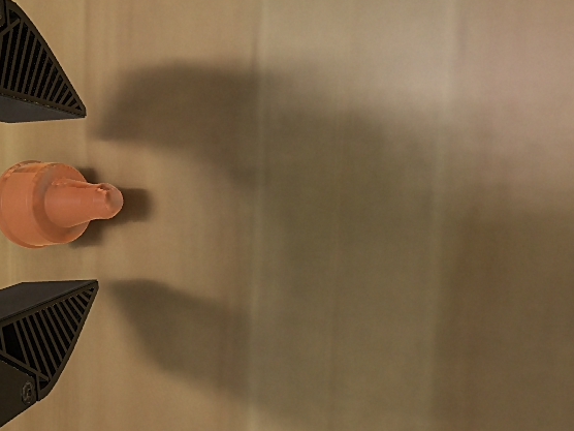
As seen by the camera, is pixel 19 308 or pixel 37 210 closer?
pixel 19 308

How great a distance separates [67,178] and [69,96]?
1.49 inches

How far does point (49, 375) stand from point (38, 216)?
0.061 meters

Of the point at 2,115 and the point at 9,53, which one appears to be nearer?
the point at 9,53

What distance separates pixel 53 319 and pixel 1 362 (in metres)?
0.028

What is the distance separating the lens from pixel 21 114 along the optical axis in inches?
6.72

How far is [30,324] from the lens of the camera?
0.147 meters

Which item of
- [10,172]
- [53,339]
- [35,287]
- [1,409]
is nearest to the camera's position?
[1,409]

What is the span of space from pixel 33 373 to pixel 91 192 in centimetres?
6.4

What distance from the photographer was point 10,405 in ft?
0.446

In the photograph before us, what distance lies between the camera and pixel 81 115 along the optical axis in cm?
18.3

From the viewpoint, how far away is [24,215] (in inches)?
7.60

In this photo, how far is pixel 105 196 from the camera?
0.619 feet

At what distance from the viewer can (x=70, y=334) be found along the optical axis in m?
0.170

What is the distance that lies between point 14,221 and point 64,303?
4.8cm

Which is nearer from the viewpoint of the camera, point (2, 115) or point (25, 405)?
point (25, 405)

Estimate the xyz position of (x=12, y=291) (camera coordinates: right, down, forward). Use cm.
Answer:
(-8.3, 2.3, 17.3)

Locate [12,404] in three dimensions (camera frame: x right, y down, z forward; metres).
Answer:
(-0.066, 0.045, 0.137)

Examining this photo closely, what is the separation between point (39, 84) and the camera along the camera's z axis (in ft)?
0.519

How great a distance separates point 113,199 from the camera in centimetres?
19.0

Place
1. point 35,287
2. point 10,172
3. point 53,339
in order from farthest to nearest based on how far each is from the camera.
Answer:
point 10,172, point 35,287, point 53,339

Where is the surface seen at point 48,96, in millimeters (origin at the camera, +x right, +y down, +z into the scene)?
(-68, -33, 162)
